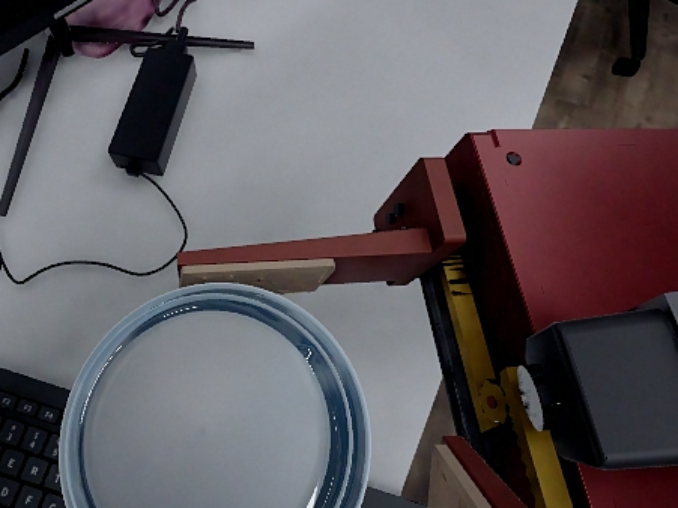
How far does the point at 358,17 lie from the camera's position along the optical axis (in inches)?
22.28

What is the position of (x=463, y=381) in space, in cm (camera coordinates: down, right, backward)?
(3.6, 3.3, -13.5)

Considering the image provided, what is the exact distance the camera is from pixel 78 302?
14.77 inches

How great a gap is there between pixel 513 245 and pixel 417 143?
407 mm

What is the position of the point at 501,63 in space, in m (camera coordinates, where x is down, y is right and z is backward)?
(-0.222, 0.181, -0.572)

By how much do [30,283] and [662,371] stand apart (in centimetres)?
44.8

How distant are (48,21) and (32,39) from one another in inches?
6.34

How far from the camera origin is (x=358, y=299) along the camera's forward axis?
0.429 meters

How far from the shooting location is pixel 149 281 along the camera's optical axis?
1.298ft

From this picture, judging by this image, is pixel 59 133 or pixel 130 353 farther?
pixel 59 133

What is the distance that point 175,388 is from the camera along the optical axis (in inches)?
2.92

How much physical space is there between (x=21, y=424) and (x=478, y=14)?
0.663m

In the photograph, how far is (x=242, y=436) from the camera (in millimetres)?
73

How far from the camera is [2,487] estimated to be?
0.294 m

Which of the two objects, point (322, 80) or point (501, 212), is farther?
point (322, 80)

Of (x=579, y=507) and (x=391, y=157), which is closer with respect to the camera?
(x=579, y=507)

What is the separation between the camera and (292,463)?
0.074 m
